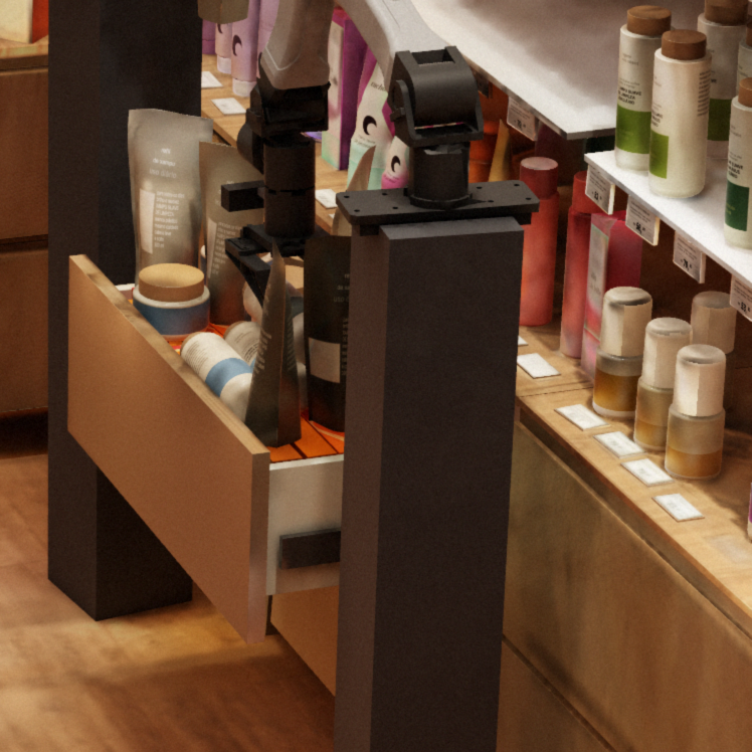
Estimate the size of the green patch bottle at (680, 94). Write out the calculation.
Physical size: about 17.3 cm
Edges: (675, 197), (684, 29)
Size in pixels = sqrt((684 - 675)^2 + (197 - 29)^2) = 168 px
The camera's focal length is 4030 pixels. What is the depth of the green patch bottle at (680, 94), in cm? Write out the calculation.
Distance from the camera = focal length * physical size / size in pixels = 4030 * 17.3 / 168 = 415.0 cm
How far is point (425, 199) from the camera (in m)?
4.050
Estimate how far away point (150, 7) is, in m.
4.855
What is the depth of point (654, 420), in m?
4.227
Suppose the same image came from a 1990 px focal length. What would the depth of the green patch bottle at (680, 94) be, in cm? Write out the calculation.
Distance from the camera = focal length * physical size / size in pixels = 1990 * 17.3 / 168 = 204.9 cm
